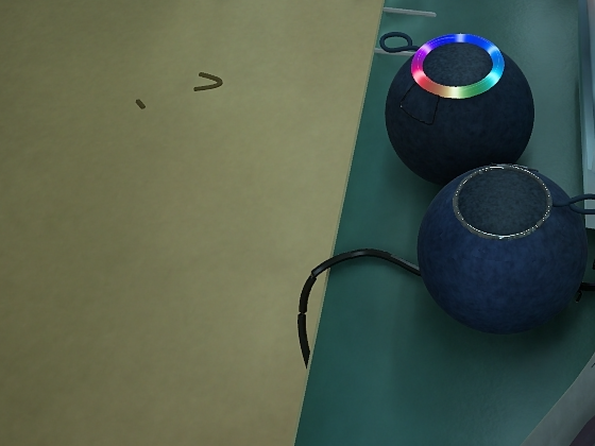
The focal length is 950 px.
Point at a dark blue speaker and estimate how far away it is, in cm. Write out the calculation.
Pixel: (466, 126)
Opposite edges: (384, 111), (533, 101)
Apparent span = sqrt((533 - 384)^2 + (111 - 101)^2) = 149 px
Real span ≈ 12.6 cm
Distance from the camera = focal length * real span / apparent span = 950 * 12.6 / 149 = 80.3 cm
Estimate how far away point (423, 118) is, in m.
0.780
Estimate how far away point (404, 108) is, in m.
0.791
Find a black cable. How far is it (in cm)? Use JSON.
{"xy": [302, 336], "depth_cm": 81.4}
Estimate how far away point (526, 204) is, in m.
0.684
